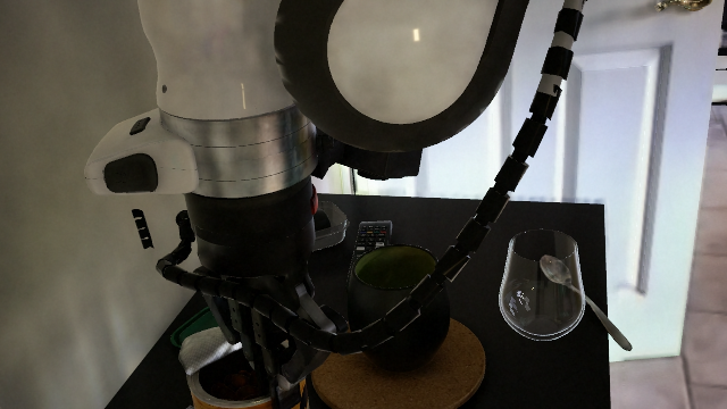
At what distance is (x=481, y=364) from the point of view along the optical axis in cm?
79.8

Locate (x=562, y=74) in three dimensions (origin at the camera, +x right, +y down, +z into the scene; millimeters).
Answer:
(79, -51, 306)

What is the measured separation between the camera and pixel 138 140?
0.432 m

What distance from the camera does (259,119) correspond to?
16.11 inches

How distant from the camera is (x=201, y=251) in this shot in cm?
46.5

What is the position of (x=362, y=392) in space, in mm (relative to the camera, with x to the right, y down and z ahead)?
(-1, 187, 774)

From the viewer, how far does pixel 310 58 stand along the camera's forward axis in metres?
0.313

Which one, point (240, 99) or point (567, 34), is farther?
point (240, 99)

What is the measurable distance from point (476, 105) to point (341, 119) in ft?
0.190

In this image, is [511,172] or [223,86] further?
[223,86]

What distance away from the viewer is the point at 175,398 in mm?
805

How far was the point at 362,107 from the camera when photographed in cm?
31.7

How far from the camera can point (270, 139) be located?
41.7 cm

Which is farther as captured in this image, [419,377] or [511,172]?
[419,377]

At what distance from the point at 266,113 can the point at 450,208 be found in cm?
74.2

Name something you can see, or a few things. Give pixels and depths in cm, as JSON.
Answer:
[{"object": "clear stemless glass", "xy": [543, 259], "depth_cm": 86.1}, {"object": "silver spoon", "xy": [604, 319], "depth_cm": 85.5}]

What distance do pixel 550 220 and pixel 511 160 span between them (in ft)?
2.554

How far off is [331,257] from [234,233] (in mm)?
596
